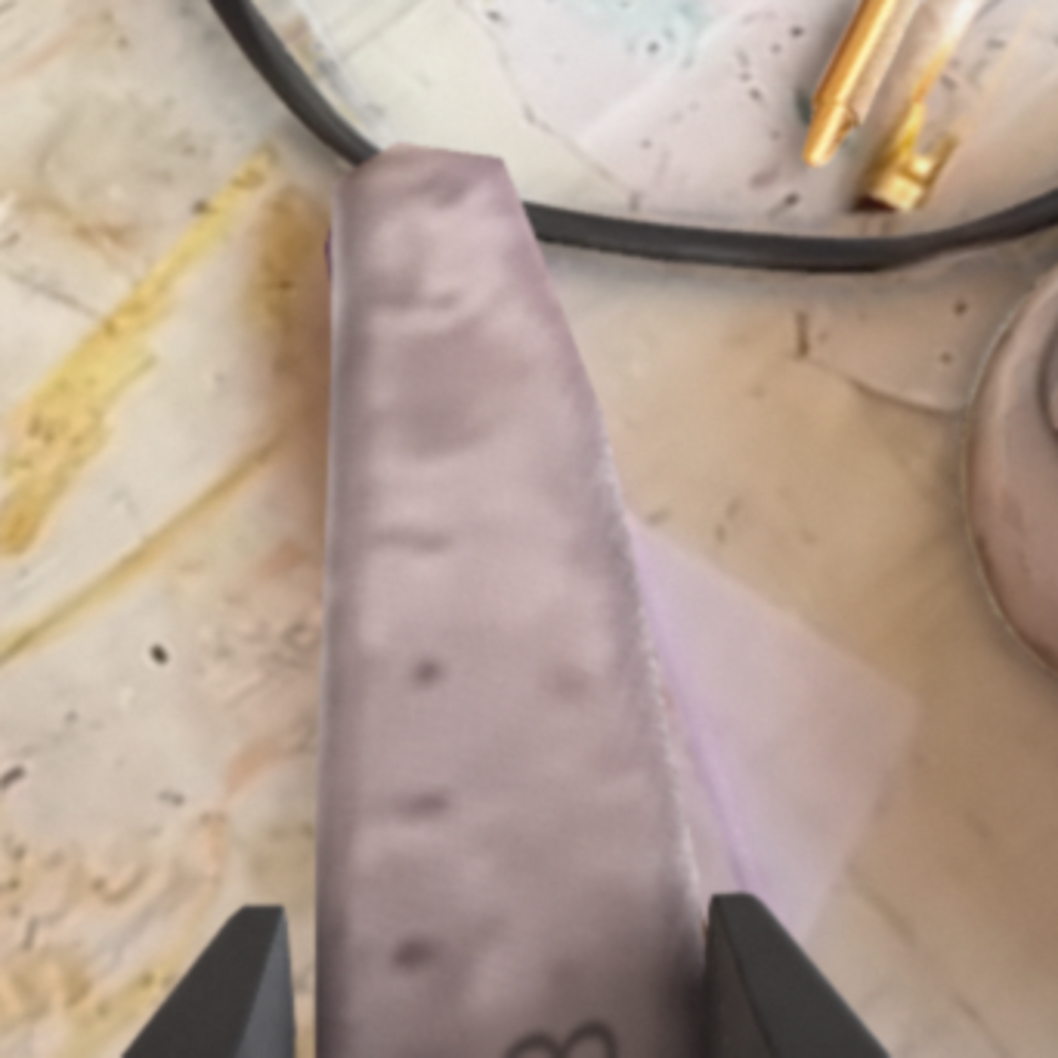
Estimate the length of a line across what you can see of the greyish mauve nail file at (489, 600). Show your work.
Actual size ≈ 2.3 cm
Edges: (322, 600), (643, 600)
Size in pixels = 643 - 322 = 321 px
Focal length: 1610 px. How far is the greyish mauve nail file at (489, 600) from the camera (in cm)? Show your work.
Distance from the camera = focal length · actual size / size in pixels = 1610 · 2.3 / 321 = 11.5 cm
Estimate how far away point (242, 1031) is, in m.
0.086
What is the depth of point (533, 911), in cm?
10.9
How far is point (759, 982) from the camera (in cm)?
9.1
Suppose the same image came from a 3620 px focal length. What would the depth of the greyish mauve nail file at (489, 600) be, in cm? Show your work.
Distance from the camera = focal length · actual size / size in pixels = 3620 · 2.3 / 321 = 25.9 cm
